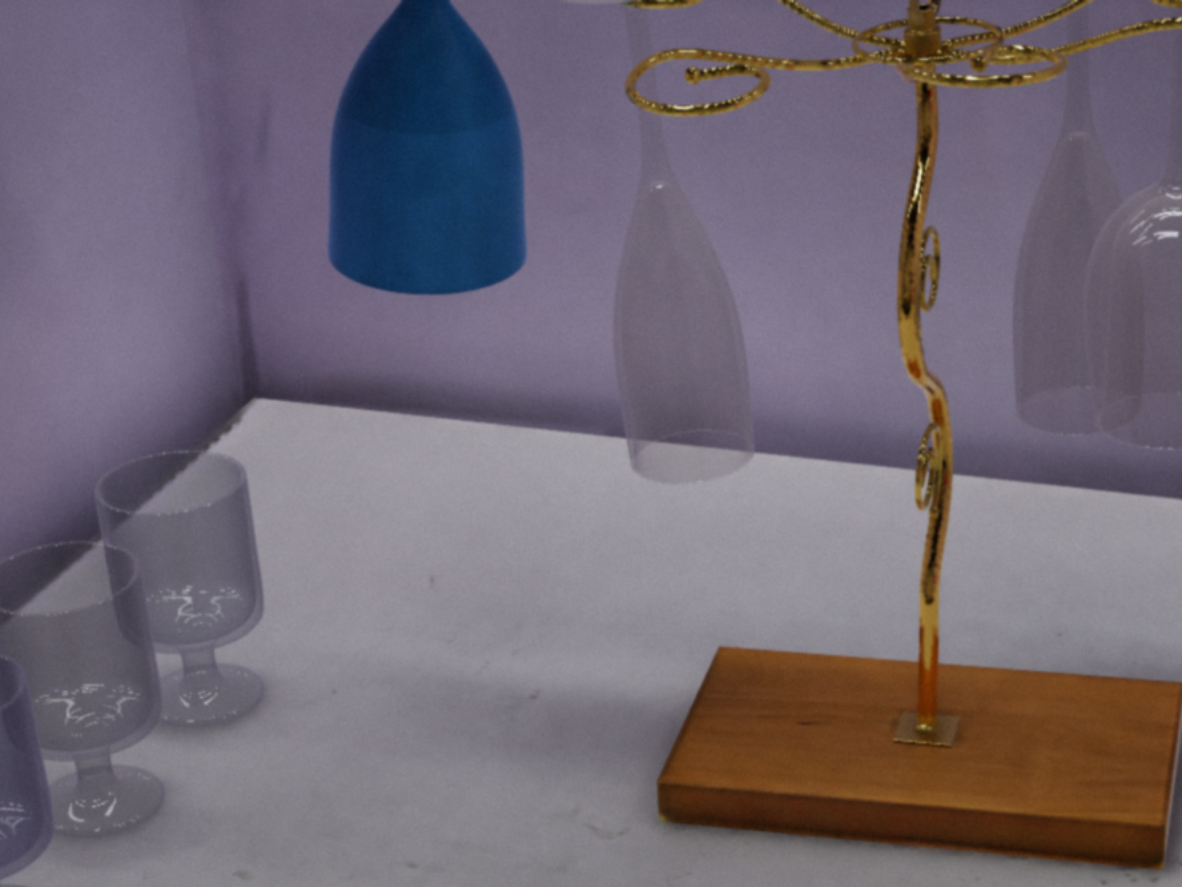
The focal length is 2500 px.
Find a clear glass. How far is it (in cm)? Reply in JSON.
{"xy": [97, 638], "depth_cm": 103.7}
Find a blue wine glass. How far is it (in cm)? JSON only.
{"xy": [405, 113], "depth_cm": 98.2}
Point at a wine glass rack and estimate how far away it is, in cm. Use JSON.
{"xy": [1050, 783], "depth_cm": 104.6}
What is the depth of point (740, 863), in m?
1.04
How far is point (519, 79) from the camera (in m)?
1.34
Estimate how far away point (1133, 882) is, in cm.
101.7
